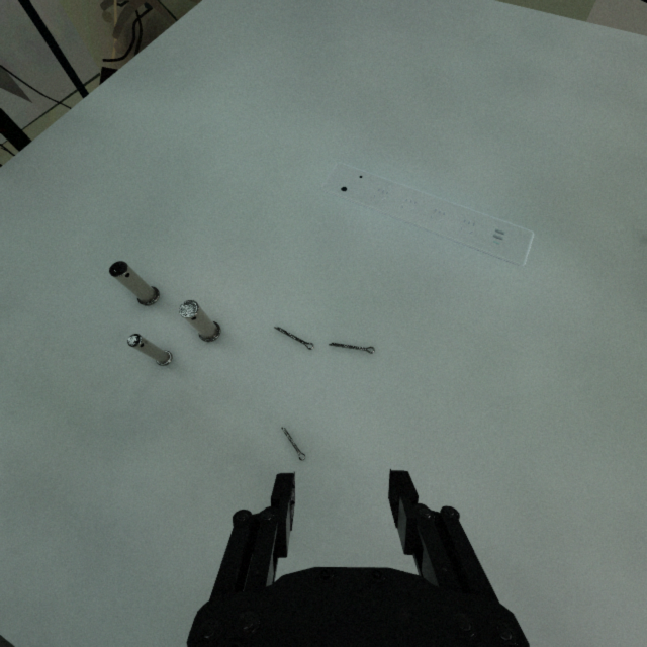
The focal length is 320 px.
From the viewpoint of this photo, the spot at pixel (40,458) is 32.6 centimeters away.
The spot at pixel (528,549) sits 29.4 centimeters from the camera.
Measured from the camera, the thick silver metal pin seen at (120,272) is 33.6 centimeters away.
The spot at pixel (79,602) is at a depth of 28.2 centimeters.
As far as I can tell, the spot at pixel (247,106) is 53.1 centimeters from the camera.
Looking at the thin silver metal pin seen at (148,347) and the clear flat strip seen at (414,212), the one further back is the clear flat strip.
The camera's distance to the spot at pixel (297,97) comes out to 54.0 centimeters.
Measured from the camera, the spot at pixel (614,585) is 28.4 centimeters away.
